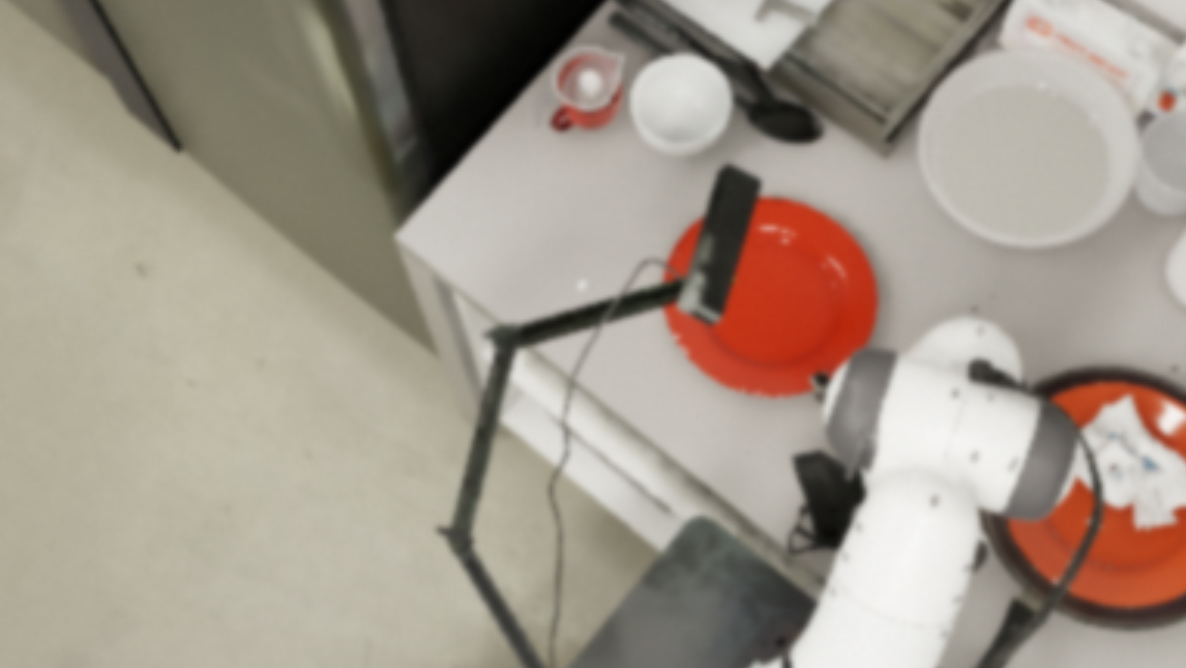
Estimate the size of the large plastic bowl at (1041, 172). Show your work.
True size ≈ 26.1 cm
Opposite edges: (918, 147), (1139, 147)
Size in the image = 1139 − 918 = 221 px
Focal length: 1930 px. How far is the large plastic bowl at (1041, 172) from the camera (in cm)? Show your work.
Depth = focal length × true size ÷ size in the image = 1930 × 26.1 ÷ 221 = 227.9 cm
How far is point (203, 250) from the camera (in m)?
3.588
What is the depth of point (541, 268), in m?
2.501
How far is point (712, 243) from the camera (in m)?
1.993
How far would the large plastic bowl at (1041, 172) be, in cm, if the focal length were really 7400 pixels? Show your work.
Depth = focal length × true size ÷ size in the image = 7400 × 26.1 ÷ 221 = 873.9 cm
